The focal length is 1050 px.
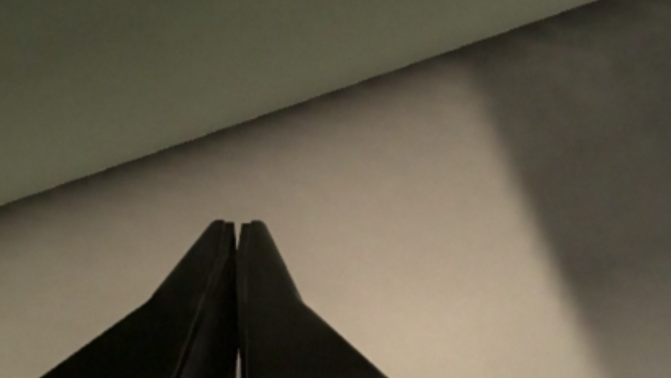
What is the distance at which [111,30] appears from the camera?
143mm

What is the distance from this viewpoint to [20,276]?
197 millimetres

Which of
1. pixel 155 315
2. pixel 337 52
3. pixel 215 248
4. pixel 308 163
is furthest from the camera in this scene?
pixel 308 163

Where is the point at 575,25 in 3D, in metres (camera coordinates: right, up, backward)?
(0.049, 0.033, -0.217)

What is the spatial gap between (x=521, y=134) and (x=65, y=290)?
0.09 m

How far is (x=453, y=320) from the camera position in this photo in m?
0.20

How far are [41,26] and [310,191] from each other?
0.262ft

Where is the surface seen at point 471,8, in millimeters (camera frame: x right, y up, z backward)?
(24, 32, -190)

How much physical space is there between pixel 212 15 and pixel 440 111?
2.82 inches

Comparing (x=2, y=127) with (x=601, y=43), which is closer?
(x=2, y=127)

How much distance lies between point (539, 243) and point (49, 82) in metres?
0.10

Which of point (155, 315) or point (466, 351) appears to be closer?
point (155, 315)

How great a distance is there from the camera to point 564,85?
213 millimetres

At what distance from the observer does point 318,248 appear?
200 millimetres

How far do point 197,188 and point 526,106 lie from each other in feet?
0.22

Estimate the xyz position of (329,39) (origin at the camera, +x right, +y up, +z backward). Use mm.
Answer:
(-1, 25, -178)

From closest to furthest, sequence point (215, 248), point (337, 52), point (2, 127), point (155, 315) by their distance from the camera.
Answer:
point (155, 315)
point (215, 248)
point (2, 127)
point (337, 52)

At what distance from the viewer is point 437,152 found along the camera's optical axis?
0.21 m

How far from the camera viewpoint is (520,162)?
0.21 m

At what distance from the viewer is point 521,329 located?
0.20 m

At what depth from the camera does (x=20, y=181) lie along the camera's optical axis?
0.614ft

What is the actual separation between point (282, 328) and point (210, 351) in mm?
15

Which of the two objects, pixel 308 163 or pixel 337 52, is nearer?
pixel 337 52
